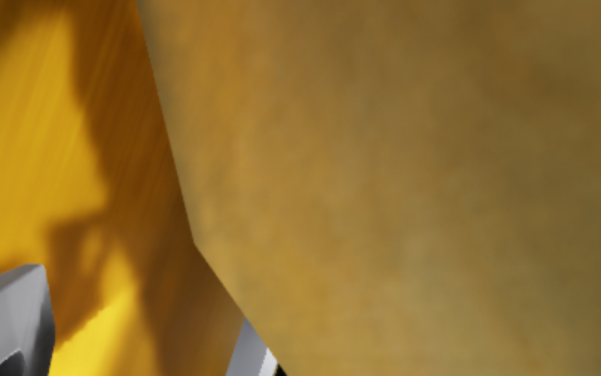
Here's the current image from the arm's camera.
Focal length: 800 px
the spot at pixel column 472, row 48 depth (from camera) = 13.7 cm
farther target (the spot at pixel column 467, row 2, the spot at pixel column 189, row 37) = the spot at pixel column 189, row 37
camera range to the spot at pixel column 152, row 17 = 31.8 cm
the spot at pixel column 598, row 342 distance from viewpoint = 13.6 cm
